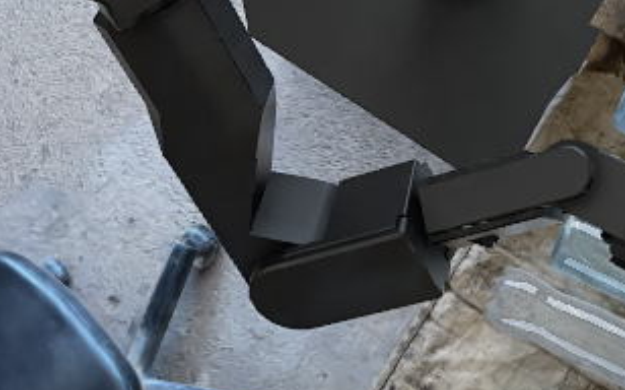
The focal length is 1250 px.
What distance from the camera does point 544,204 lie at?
98.6 centimetres

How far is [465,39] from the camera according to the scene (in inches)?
73.81

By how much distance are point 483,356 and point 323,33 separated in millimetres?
812

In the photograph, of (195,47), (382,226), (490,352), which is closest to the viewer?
(195,47)

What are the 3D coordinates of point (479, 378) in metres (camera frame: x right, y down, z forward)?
(0.172, 0.189, 1.287)

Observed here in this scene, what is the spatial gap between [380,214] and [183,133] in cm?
17.4

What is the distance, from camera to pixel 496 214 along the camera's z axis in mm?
1004

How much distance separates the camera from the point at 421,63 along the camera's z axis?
190.0cm

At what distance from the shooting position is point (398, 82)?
1912 millimetres

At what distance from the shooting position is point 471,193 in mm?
1016

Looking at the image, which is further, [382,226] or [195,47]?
[382,226]

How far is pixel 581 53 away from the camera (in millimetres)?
1807

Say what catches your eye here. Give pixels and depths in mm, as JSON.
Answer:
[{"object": "office chair", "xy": [15, 388], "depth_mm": 1894}]

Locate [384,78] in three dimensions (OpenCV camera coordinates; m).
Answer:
(0.111, -0.180, 1.921)

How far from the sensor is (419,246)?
1.028 metres

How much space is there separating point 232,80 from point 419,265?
0.706 ft

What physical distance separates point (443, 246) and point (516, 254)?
0.741 feet
